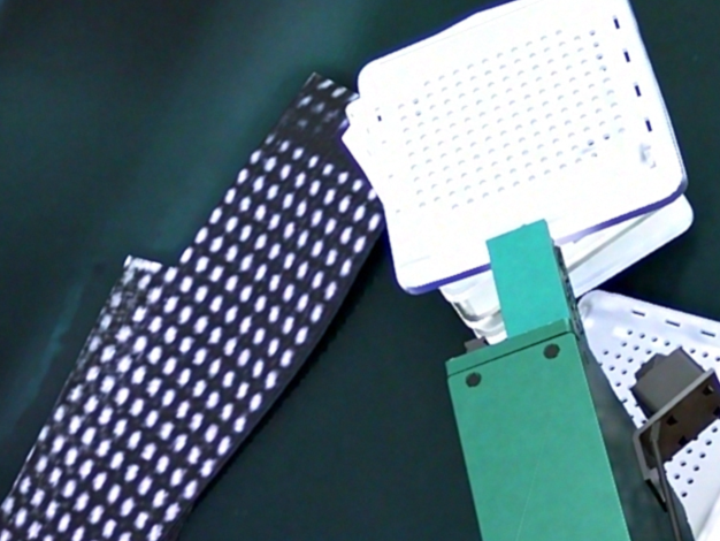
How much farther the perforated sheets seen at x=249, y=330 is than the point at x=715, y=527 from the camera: 172 mm.
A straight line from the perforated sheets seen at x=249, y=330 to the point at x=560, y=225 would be 285 mm long.
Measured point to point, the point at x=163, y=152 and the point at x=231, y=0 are 107 mm apart.
